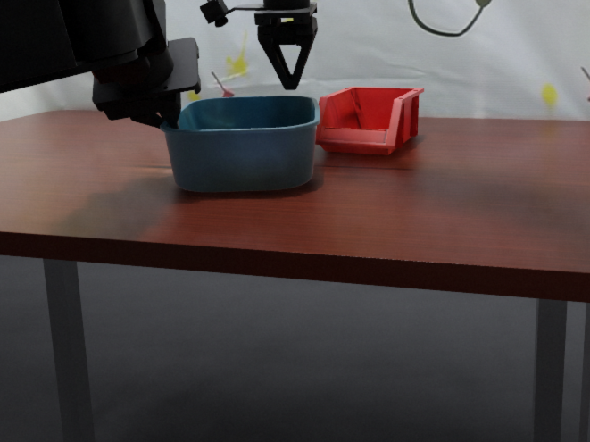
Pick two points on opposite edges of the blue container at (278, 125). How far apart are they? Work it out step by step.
Actual span ≈ 14.9 cm
Opposite edges: (166, 146), (315, 141)
Span in pixels = √((315 - 166)² + (146 - 141)²) = 149 px
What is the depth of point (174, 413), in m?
1.50
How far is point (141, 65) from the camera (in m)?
0.58
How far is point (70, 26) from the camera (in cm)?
48.6
